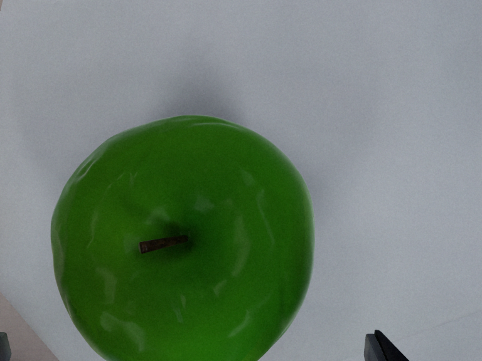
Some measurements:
- fingertips → the green apple: 3.1 cm.
- fingertips → pixel (405, 167): 12.3 cm.
- fingertips → pixel (174, 103): 9.5 cm.
- fingertips → pixel (222, 94): 9.7 cm.
